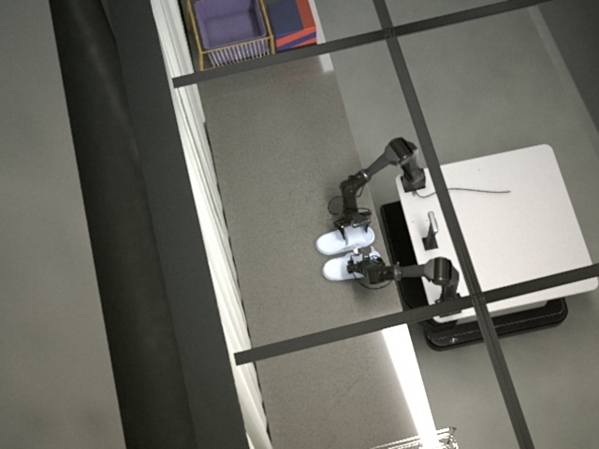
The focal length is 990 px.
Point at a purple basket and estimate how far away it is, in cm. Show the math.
Position in the image: (239, 26)
Opposite edges: (195, 35), (267, 18)
Span in the image = √((267 − 195)² + (35 − 18)²) = 74 px
Actual span ≈ 31.8 cm
Distance = focal length × actual span / span in the image = 990 × 31.8 / 74 = 425.4 cm
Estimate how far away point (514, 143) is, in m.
5.172
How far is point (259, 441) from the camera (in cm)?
331.5
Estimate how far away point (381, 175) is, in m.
5.132
